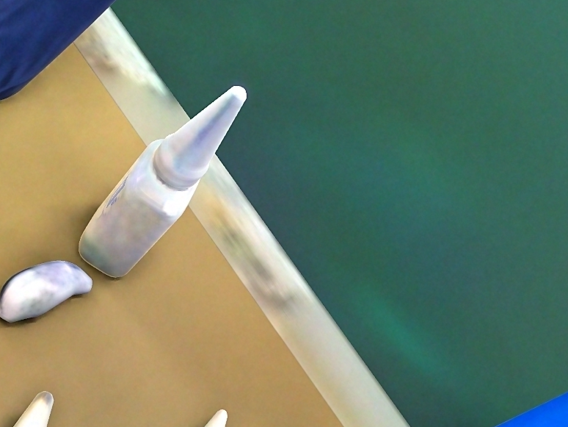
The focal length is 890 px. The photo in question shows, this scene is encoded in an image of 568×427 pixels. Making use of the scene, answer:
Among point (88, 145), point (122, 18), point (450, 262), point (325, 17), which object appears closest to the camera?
point (88, 145)

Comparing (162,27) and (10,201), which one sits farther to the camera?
(162,27)

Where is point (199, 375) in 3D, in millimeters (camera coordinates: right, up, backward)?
(-44, -85, -469)

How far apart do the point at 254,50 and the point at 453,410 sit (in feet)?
0.93

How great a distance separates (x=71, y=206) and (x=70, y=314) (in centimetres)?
6.4

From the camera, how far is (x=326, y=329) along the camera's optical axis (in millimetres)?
533

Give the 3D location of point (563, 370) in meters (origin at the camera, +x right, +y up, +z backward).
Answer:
(0.203, -0.113, -0.646)

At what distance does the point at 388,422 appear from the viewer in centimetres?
52.3

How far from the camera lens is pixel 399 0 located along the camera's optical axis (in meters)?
0.78

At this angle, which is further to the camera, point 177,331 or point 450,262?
point 450,262

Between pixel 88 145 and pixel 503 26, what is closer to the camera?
pixel 88 145

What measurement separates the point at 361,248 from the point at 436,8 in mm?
312

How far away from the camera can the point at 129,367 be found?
45.0cm

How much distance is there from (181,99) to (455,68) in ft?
0.98

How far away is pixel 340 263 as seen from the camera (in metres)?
0.58

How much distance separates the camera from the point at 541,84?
0.84m

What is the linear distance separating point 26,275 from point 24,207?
51 millimetres

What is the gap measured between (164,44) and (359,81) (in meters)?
0.17

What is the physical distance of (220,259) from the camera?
1.692ft

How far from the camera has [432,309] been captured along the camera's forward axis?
0.60 m

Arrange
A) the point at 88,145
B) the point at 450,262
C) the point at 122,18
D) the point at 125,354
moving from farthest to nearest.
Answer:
the point at 450,262 → the point at 122,18 → the point at 88,145 → the point at 125,354

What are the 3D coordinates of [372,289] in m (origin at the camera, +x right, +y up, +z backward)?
(0.058, -0.049, -0.580)

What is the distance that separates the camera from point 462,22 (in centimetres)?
82.0
